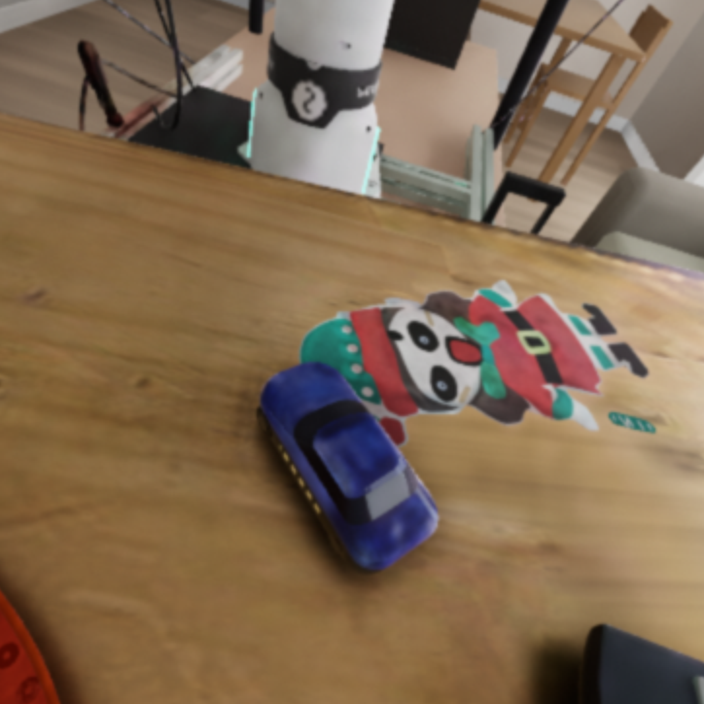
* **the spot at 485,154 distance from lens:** 75.8 cm
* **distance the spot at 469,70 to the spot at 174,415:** 131.0 cm
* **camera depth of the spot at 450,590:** 12.2 cm
